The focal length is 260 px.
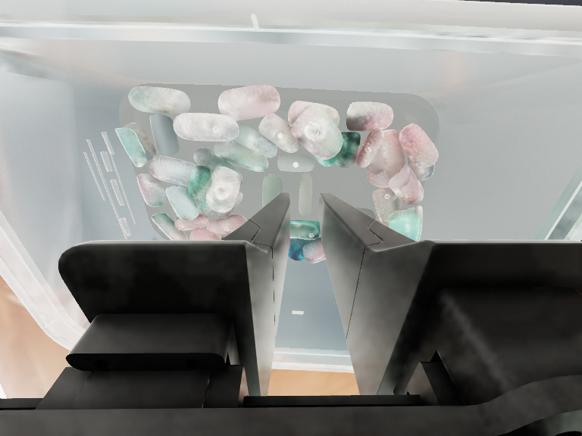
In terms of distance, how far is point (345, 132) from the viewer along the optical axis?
0.102 m

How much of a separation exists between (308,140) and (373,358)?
7.7cm

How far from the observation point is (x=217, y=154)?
0.111 meters

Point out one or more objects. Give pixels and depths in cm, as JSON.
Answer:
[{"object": "slim press-on nail", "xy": [307, 194], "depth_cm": 11.8}, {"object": "mottled grey-pink rounded slab", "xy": [361, 111], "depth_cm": 9.8}]

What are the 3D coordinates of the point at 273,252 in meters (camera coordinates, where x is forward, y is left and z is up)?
(0.064, 0.004, -0.009)

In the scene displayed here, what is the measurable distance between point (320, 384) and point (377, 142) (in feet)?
0.671

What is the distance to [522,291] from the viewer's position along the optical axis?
0.137 ft

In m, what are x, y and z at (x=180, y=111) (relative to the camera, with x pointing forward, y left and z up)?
(0.103, 0.044, 0.043)

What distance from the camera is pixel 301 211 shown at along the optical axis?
123 mm

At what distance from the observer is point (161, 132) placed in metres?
0.106

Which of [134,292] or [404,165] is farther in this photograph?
[404,165]

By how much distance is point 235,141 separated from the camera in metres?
0.109

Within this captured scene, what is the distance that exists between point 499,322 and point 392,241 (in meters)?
0.030

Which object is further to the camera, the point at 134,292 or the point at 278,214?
the point at 278,214

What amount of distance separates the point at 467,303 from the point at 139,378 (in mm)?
52

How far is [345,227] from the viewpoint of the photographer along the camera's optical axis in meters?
0.074

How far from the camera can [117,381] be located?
39 millimetres
